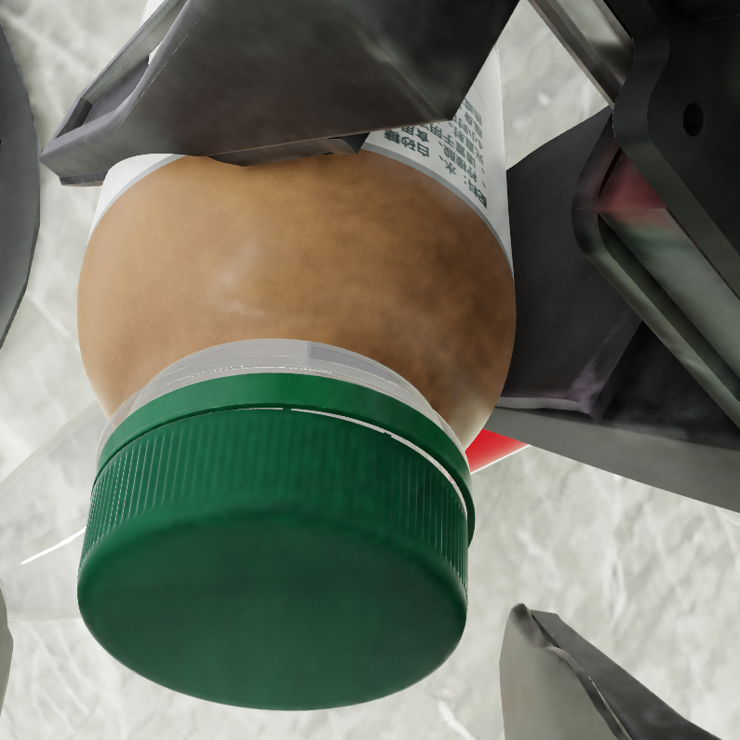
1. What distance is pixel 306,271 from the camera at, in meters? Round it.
0.13 m
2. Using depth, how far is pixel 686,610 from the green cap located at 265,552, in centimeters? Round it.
28 cm
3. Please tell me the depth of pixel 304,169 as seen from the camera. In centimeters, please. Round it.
14 cm
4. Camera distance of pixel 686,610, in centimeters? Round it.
38 cm
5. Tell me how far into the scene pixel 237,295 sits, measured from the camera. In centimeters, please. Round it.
13 cm
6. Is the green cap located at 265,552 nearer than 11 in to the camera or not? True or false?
True
